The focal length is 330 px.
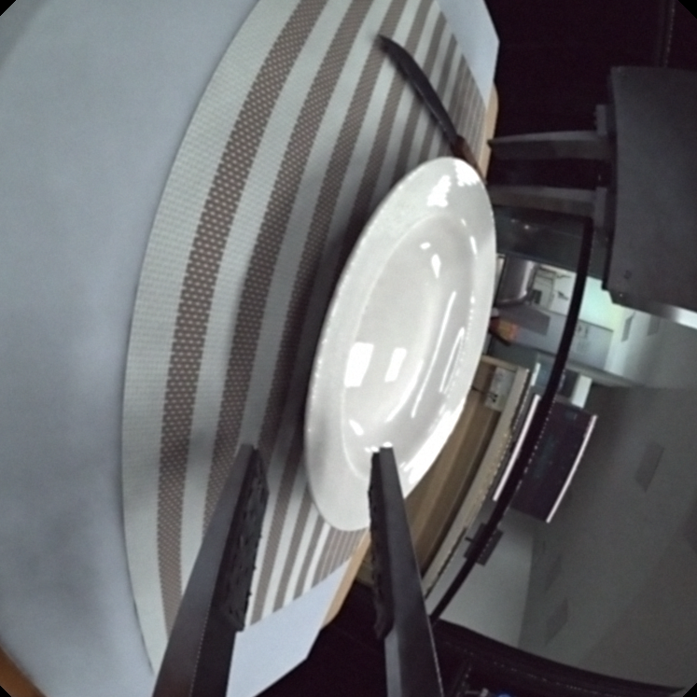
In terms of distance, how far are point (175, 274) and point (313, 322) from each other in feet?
0.217

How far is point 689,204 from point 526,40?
50.93 inches

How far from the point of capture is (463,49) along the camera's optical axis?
0.178 m

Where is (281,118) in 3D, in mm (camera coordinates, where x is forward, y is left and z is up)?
(92, 23, 78)

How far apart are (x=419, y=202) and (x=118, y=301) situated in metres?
0.111

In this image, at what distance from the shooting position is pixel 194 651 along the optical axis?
0.133ft

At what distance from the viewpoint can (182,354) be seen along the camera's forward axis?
0.092 meters

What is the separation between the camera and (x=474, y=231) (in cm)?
18.8

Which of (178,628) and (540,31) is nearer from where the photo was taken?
(178,628)

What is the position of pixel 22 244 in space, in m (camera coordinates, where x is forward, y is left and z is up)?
(0.047, 0.074, 0.024)

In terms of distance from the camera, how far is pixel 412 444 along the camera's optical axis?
22.3 cm

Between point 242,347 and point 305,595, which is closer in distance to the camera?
point 242,347

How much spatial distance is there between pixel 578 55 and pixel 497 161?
615 mm

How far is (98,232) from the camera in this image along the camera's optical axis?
2.47 inches

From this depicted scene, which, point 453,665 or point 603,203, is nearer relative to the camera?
point 603,203

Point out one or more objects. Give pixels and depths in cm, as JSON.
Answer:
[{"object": "white plate", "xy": [384, 357], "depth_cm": 18.4}, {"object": "steak knife", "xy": [425, 91], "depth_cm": 14.4}]

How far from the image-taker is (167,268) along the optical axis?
8.1cm

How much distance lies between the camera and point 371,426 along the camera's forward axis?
20.1cm
